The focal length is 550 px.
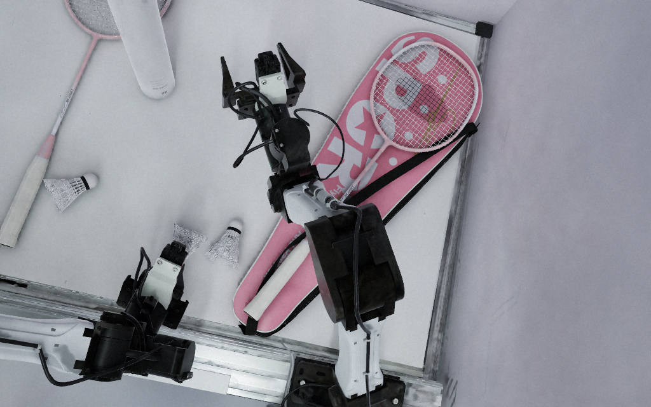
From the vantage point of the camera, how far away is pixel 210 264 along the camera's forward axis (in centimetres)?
99.6

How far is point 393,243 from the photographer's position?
1062 millimetres

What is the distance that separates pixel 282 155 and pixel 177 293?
0.27m

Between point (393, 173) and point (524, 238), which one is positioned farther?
point (393, 173)

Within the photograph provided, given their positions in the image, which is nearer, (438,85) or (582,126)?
(582,126)

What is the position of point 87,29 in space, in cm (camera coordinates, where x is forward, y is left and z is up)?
(103.2, 44.4, 32.5)

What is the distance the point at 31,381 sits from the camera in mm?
899

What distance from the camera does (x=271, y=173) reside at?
41.31 inches

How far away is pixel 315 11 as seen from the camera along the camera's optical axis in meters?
1.14

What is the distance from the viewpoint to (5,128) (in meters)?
0.98

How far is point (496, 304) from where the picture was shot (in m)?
0.92

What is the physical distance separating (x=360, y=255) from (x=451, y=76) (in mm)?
597

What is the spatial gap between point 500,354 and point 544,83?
1.477 feet

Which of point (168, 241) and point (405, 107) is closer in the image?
point (168, 241)

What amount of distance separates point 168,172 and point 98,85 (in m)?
0.21

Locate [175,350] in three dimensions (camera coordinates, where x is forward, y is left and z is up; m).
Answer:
(0.750, 0.204, -0.199)

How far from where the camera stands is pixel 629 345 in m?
0.59
